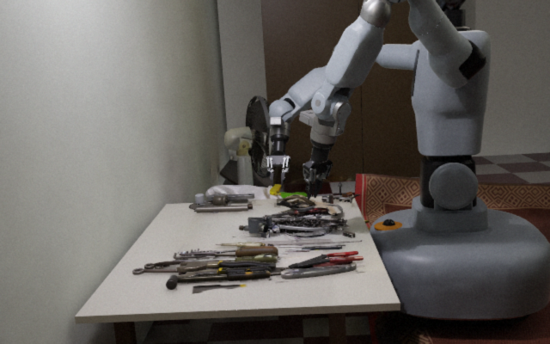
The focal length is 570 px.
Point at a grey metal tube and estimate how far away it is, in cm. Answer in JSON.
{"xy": [242, 207], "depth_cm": 202.0}
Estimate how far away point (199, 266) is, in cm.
146.0
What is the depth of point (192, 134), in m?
2.93
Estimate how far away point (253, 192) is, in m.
2.41
